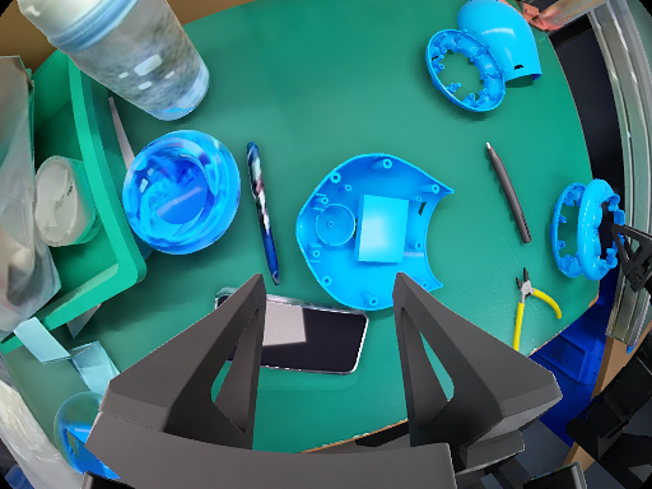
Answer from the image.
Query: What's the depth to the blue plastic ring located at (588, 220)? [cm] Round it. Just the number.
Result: 23
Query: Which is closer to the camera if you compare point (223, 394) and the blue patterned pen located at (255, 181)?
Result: point (223, 394)
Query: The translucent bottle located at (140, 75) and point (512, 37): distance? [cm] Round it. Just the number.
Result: 40
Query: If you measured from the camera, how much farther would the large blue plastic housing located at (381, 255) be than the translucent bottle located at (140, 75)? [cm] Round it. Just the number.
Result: 13
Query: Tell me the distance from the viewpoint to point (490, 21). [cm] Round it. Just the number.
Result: 22
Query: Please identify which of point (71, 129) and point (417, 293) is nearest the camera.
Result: point (417, 293)
